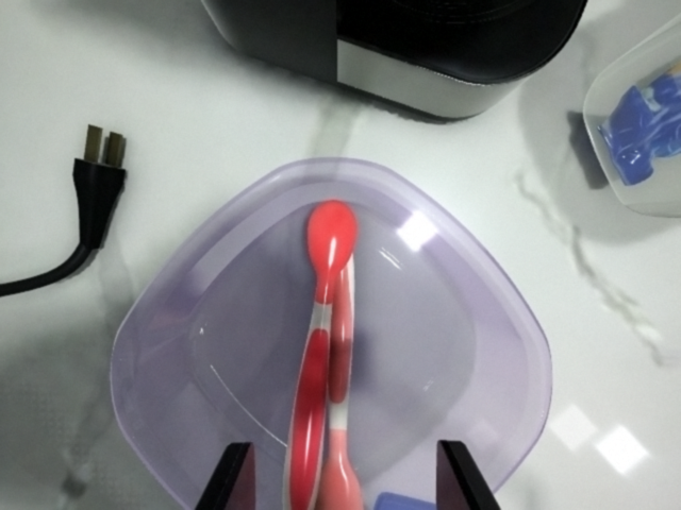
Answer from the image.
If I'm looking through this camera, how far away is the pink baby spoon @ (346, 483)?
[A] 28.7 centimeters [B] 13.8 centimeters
B

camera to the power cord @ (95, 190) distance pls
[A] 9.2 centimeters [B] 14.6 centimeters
B

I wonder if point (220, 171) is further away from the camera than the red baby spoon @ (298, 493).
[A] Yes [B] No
A

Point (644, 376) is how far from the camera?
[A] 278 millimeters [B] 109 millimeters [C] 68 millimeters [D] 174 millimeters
D

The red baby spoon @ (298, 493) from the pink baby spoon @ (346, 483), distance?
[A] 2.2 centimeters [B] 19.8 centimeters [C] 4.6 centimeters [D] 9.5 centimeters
A

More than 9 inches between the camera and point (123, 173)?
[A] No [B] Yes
A

